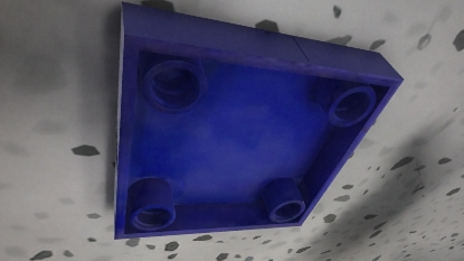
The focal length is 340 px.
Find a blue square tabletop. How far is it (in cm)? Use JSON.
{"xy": [242, 126], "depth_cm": 23.9}
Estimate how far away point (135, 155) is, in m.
0.231
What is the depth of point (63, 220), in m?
0.270
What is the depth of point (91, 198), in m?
0.261
